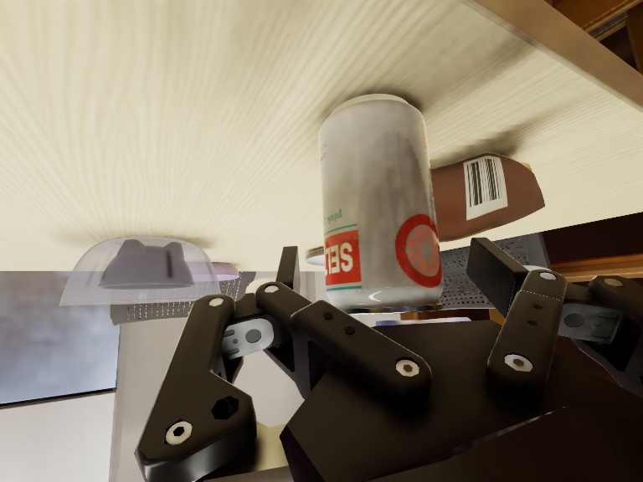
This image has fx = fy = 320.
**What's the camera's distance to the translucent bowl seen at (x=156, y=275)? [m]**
Around 0.390 m.

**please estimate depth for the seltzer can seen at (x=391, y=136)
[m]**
About 0.146 m from the camera.

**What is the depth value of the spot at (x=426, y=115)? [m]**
It's 0.178 m away.

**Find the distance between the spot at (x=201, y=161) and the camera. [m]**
I'd say 0.222 m.

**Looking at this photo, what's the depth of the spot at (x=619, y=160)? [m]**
Roughly 0.255 m from the viewpoint.

